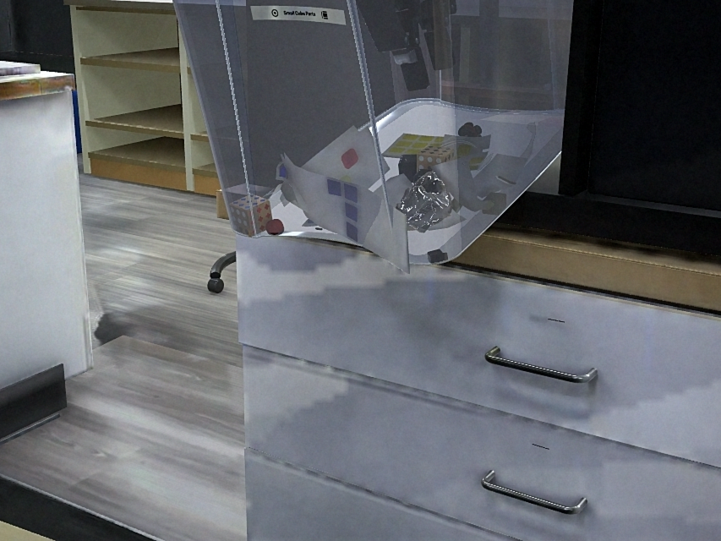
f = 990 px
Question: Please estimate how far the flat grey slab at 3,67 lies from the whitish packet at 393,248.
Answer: 179.4 centimetres.

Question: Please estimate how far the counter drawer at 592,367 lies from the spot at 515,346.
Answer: 8.0 centimetres.

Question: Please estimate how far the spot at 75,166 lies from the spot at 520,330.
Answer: 177.3 centimetres.

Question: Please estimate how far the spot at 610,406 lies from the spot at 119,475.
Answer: 156.1 centimetres.

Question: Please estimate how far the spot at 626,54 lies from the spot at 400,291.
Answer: 32.7 centimetres.

